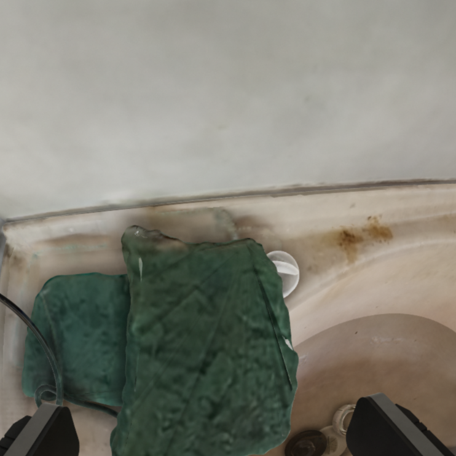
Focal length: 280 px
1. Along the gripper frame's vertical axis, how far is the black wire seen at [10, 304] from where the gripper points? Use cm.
It's 2.3 cm up in the gripper's frame.
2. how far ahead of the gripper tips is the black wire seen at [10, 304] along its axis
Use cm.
About 3.4 cm.
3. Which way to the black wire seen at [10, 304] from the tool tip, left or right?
Left!
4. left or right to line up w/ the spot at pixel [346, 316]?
The spot at pixel [346, 316]? right.
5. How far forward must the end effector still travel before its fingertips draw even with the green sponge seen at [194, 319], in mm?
Roughly 45 mm.
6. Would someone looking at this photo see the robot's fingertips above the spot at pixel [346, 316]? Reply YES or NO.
NO.
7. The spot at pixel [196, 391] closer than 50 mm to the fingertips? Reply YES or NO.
YES
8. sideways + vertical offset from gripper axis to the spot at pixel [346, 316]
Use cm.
It's 14.4 cm right and 4.1 cm down in the gripper's frame.
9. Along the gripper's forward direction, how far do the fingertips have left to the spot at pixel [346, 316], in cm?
About 16.8 cm, forward only.
